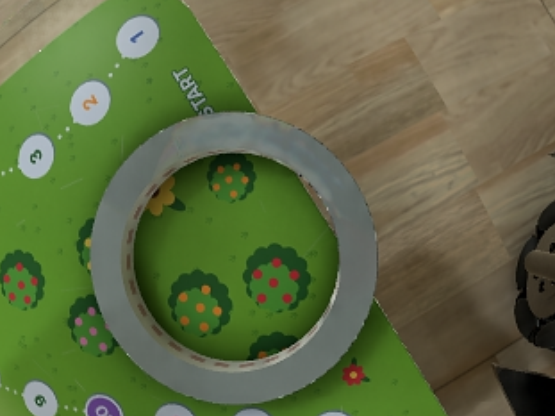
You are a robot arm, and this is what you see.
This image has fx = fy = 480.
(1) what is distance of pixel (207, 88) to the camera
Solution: 195 mm
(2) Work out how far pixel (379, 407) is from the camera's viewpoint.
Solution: 188 mm
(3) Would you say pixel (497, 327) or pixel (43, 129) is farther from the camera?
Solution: Pixel (497, 327)
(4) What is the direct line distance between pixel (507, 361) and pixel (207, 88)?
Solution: 445 mm
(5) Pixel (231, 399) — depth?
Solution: 178 mm
